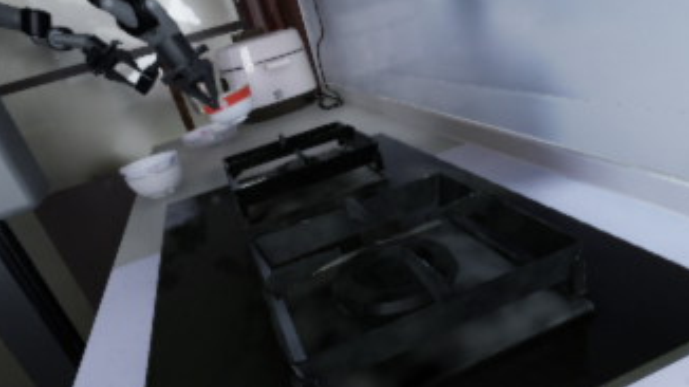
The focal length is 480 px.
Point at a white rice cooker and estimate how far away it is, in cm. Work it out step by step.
Pixel: (271, 72)
Opposite edges: (250, 29), (279, 115)
Size in pixels = sqrt((279 - 250)^2 + (115 - 29)^2) = 91 px
Physical size ≈ 26.4 cm
Depth = focal length * physical size / size in pixels = 480 * 26.4 / 91 = 139.3 cm
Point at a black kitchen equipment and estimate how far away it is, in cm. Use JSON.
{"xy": [552, 259], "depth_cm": 32.6}
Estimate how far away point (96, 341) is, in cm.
51.9
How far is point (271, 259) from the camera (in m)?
0.48
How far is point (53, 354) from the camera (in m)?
1.17
